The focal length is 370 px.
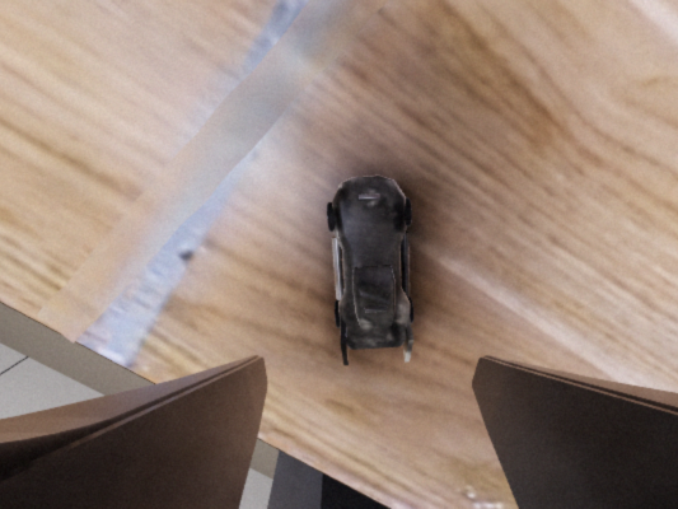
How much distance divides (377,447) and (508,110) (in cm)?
14.8

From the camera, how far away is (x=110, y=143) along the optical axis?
13.5 centimetres

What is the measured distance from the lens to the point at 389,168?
5.39 inches

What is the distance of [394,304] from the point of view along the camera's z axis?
131mm

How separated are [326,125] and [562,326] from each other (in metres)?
0.124

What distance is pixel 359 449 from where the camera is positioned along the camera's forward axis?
6.60 inches

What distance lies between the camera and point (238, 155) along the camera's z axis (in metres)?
0.136

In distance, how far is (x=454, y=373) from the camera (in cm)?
15.8

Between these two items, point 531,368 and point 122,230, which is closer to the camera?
point 531,368

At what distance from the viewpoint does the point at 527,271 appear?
146 millimetres

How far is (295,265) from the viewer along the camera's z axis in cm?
14.6

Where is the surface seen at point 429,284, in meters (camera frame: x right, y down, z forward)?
(0.036, 0.012, 0.148)

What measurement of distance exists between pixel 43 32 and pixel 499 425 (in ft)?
0.594

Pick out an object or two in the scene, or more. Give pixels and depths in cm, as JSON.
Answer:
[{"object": "black toy car", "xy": [378, 308], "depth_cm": 12.9}]

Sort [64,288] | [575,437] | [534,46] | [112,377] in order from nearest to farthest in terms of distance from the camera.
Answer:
[575,437] → [534,46] → [64,288] → [112,377]

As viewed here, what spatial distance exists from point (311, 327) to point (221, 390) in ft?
0.286

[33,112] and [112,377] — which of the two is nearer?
[33,112]

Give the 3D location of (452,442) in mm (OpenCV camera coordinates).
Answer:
(51, 84, 167)
